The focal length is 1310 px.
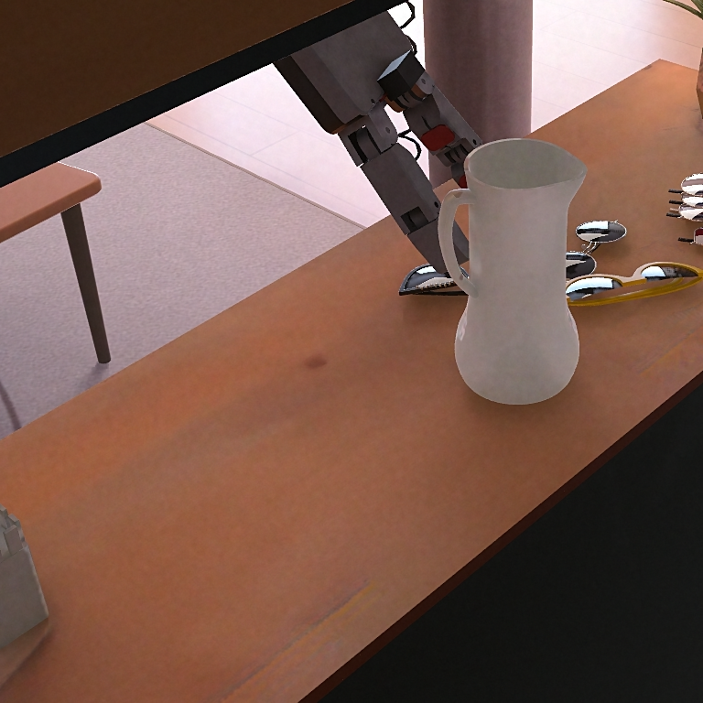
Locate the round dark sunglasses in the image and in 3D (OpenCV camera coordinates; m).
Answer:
(608, 231), at (0.254, -0.119, 1.295)

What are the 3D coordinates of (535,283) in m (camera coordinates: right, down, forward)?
(0.145, -0.054, 1.035)

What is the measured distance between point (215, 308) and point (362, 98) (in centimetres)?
160.3

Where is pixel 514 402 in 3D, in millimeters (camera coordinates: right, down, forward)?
(136, 42, 1094)

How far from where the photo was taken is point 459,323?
3.644ft

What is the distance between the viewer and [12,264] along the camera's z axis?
9.423 ft

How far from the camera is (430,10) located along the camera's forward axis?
1.837 m

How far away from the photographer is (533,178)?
105.8cm

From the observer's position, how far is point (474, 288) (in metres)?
1.059

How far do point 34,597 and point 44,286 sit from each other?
1931mm

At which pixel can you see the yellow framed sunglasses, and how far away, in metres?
[651,269], 1.226 metres

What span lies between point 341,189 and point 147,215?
1.485 feet

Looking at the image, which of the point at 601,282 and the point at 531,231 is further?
the point at 601,282

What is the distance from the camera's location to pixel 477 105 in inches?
74.02

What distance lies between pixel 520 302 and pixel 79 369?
64.73 inches

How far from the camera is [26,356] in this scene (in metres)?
2.593

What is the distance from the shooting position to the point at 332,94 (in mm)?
1100

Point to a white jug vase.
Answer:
(522, 339)

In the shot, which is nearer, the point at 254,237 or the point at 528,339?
the point at 528,339
